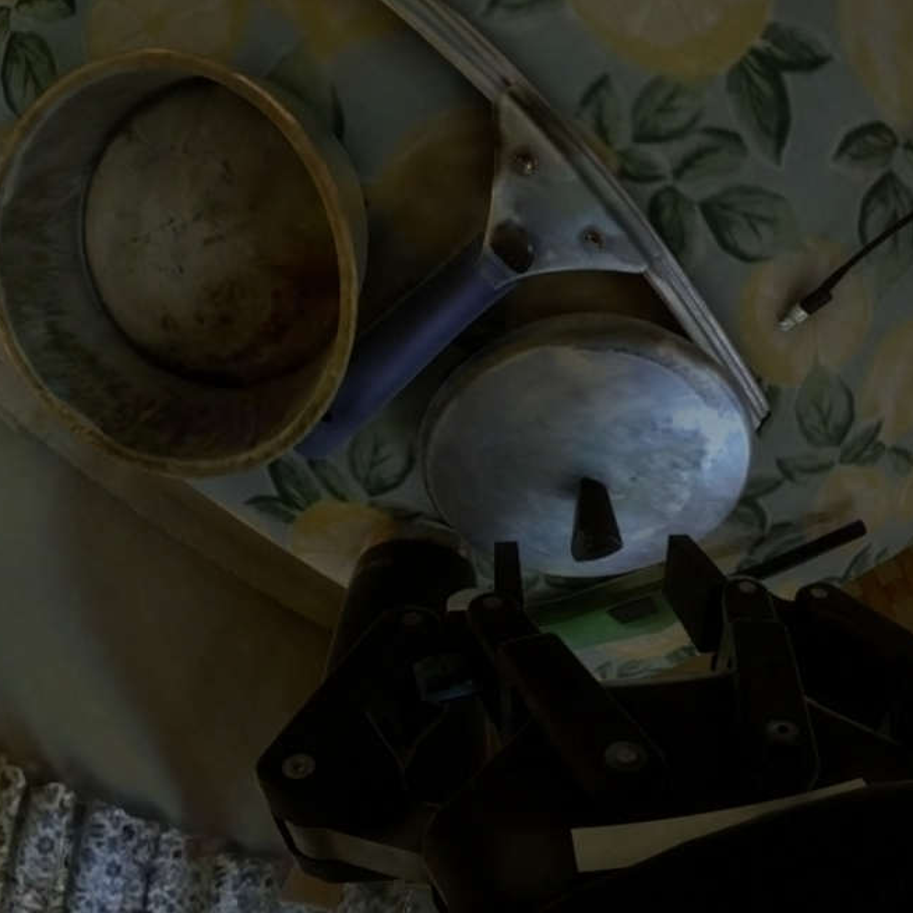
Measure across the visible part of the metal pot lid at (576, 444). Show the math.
True span ~ 14.8 cm
Edges: (418, 444), (755, 444)
Span in pixels = 755 - 418 = 337 px
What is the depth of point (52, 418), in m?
0.99
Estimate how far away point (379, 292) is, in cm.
20.5
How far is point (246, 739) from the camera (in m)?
1.09
